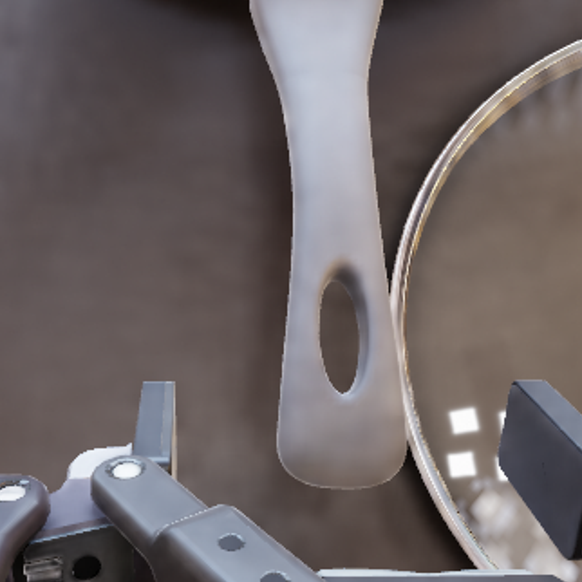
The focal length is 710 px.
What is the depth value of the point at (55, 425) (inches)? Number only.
10.0
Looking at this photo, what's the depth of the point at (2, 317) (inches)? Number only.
10.5
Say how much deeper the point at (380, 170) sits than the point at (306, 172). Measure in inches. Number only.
4.1
